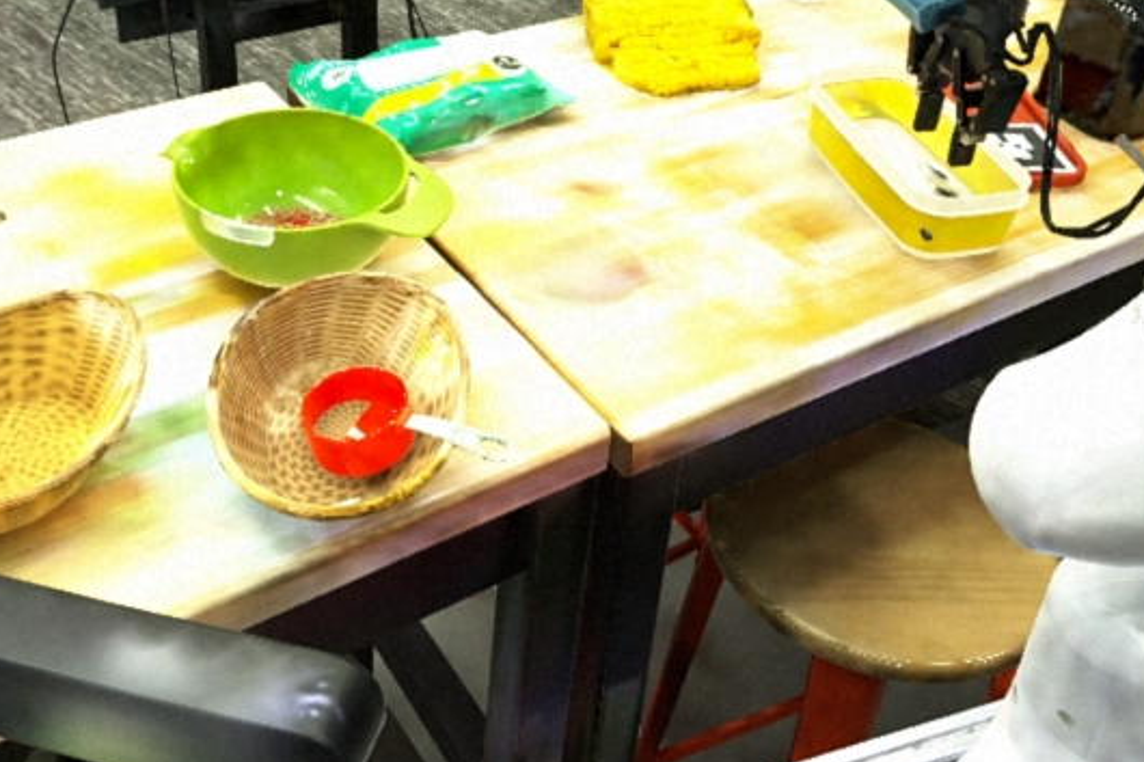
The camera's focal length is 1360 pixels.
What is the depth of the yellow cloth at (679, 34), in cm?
144.7
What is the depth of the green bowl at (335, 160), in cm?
109.4
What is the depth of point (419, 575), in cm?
93.8
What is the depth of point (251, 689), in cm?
36.1
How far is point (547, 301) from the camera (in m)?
1.094
